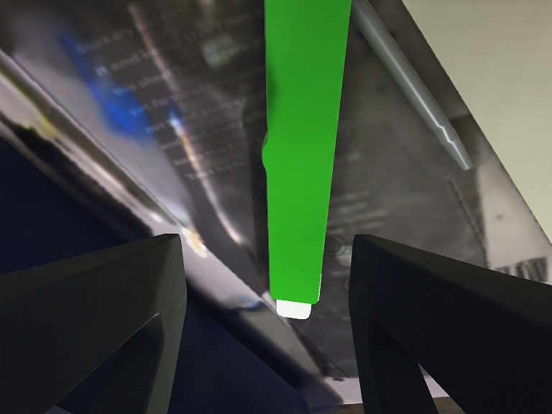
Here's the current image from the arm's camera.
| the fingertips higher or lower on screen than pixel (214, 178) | Lower. |
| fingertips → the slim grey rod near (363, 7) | 0.054 metres. |
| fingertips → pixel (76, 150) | 0.076 metres. |
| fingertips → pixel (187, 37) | 0.056 metres. |
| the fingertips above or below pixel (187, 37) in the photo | Below. |
